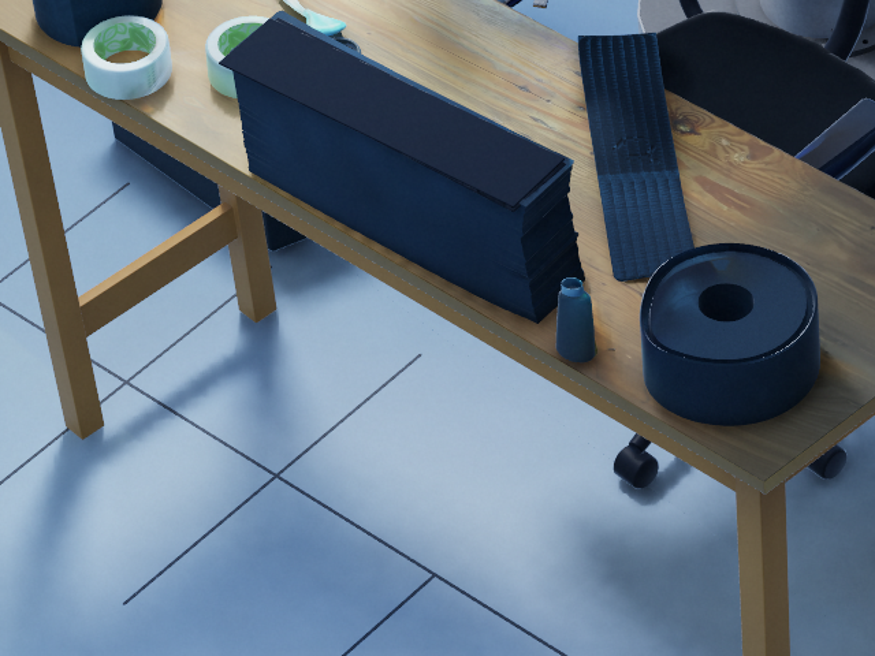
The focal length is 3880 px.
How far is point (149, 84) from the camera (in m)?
4.66
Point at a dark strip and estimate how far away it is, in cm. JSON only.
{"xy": [654, 217], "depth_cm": 444.8}
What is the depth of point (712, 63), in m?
5.03
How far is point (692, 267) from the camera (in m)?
4.27
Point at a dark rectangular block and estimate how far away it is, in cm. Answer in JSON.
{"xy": [395, 100], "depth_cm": 434.7}
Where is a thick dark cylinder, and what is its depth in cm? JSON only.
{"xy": [700, 357], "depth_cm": 416.9}
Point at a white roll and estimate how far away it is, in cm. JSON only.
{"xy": [146, 29], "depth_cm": 469.7}
